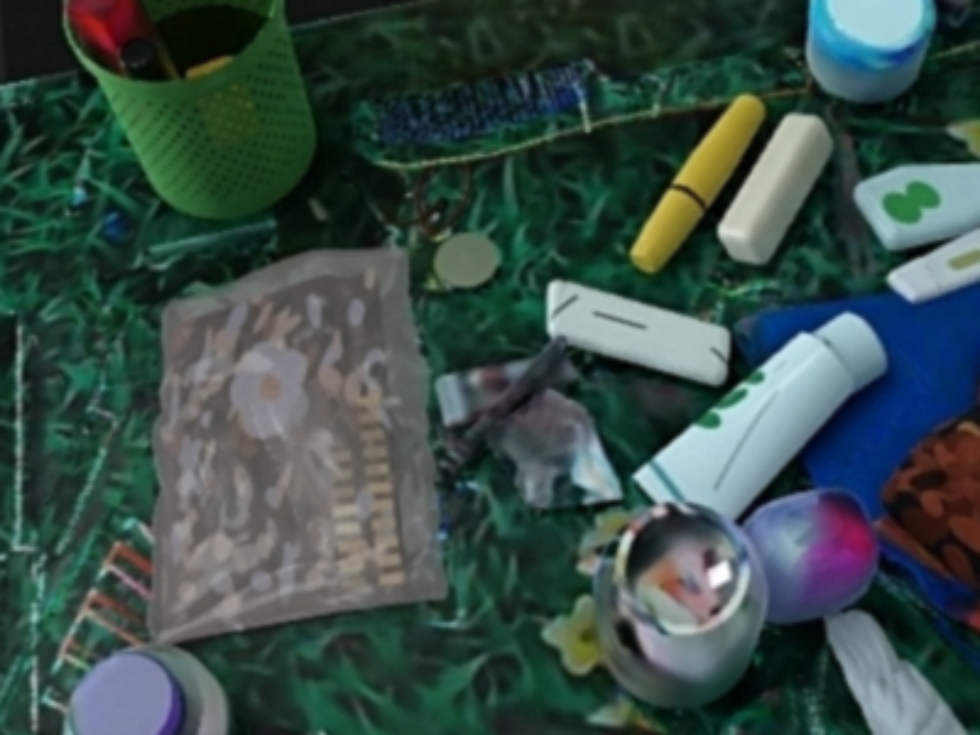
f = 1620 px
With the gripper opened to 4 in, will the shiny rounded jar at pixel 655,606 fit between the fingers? yes
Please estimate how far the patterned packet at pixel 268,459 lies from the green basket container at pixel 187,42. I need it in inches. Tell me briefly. Estimated: 7.4 in.
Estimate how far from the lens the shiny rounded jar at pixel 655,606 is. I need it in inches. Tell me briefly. The depth is 21.1 in.
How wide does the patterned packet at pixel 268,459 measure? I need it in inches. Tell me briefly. It's about 4.2 in across.
